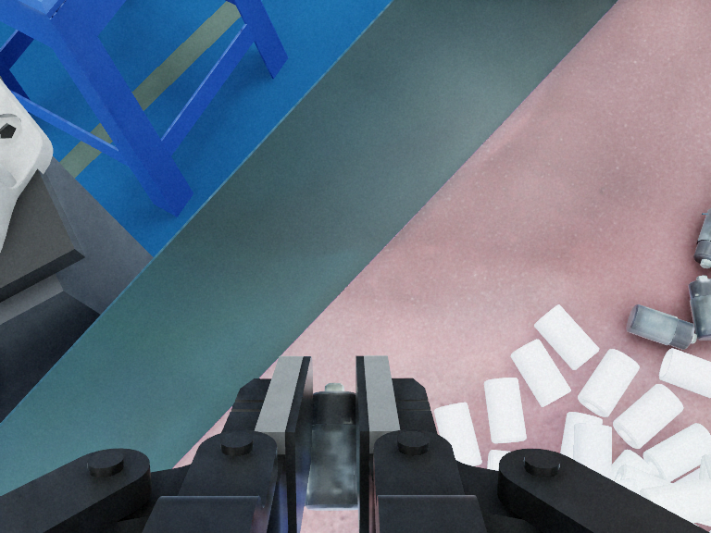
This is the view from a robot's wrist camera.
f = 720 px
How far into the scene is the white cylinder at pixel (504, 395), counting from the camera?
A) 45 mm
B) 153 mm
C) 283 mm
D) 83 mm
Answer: C
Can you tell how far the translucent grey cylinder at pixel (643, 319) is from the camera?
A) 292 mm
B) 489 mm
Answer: A
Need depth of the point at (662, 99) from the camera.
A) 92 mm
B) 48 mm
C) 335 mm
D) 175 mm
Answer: C
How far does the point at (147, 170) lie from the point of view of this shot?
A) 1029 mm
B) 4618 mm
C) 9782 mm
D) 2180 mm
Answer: A
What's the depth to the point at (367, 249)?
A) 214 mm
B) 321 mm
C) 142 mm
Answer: B
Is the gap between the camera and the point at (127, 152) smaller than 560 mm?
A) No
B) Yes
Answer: A
